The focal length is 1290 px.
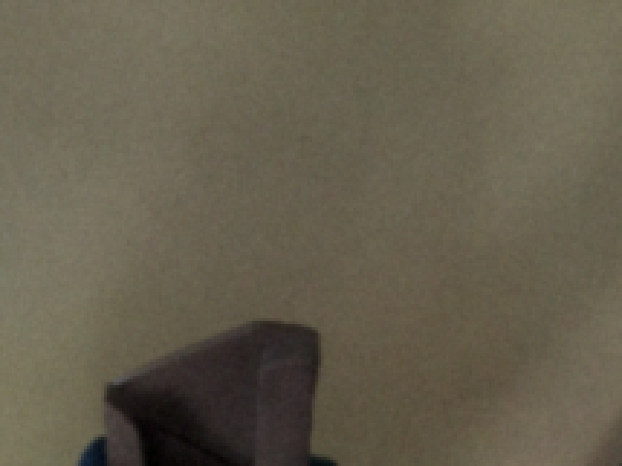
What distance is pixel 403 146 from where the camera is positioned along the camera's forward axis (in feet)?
0.473

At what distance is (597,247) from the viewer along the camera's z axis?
0.157 m

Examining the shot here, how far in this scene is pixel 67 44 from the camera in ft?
0.430

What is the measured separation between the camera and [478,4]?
0.134m

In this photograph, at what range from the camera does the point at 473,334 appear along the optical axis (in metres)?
0.165

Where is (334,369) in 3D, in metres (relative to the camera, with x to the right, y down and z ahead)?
(0.003, 0.017, 0.167)

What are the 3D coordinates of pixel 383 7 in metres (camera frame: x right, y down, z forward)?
(0.007, -0.023, 0.132)

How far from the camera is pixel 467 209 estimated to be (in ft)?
0.496

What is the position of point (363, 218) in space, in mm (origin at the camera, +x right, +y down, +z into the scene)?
(6, -2, 151)

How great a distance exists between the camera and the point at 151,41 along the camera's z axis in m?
0.132

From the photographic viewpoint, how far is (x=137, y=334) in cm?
16.0

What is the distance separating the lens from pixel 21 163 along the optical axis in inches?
5.53
